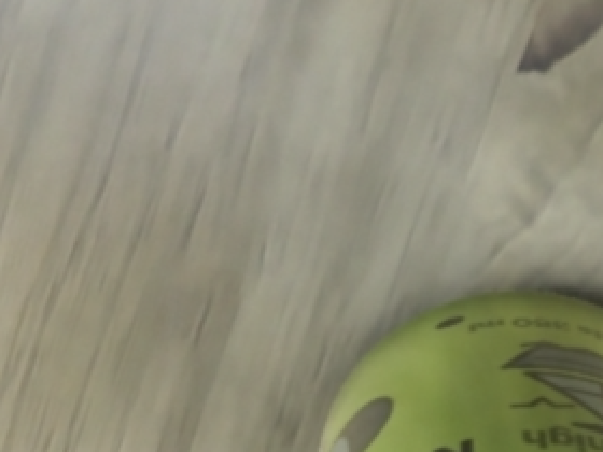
How far is the spot at (431, 29) located from the spot at (207, 343)?
Options: 8.1 centimetres | 11.4 centimetres | 16.0 centimetres
8.1 centimetres
Estimate the distance between the camera and the spot at (431, 29).
Options: 114.7 centimetres | 74.5 centimetres | 48.4 centimetres | 31.5 centimetres
31.5 centimetres
I want to know how far the spot at (207, 343) is from the camera.
Options: 11.4 centimetres | 33.9 centimetres | 19.7 centimetres | 58.4 centimetres
33.9 centimetres
How far is the spot at (22, 233) from where the picture was taken?
Options: 67.0 centimetres | 33.5 centimetres | 16.7 centimetres | 8.4 centimetres
33.5 centimetres
How distant is the spot at (414, 93) from the spot at (263, 7)?
Options: 3.4 centimetres | 6.4 centimetres
3.4 centimetres
Work out how far the spot at (229, 57) is from the camera's viewpoint.
Options: 56.3 centimetres | 99.1 centimetres | 18.2 centimetres | 32.0 centimetres
32.0 centimetres
Measure the spot at (22, 233) to the spot at (229, 57), straight line.
Options: 12.0 centimetres | 5.6 centimetres | 25.4 centimetres | 2.7 centimetres
5.6 centimetres
Need depth of the spot at (263, 7) from the camera.
Options: 31.6 centimetres | 19.2 centimetres
31.6 centimetres
